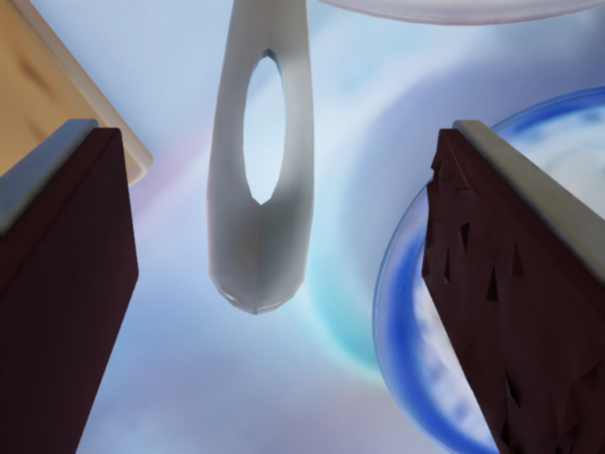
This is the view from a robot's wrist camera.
Is the steel ladle at (254,280) or the spot at (379,282) the nearer one?
The steel ladle at (254,280).
Who's closer to the camera, the spot at (235,80) or the spot at (24,145)?
The spot at (235,80).
The spot at (310,210) or the spot at (592,99): which one is farther away from the camera?
The spot at (592,99).
the depth at the spot at (29,9)? Roughly is fine. Say it as you would aloud.
Twenty-three centimetres.
What's the depth of the spot at (306,217) in this frame? Roughly is fine. Say it as you would aloud.
Nine centimetres.
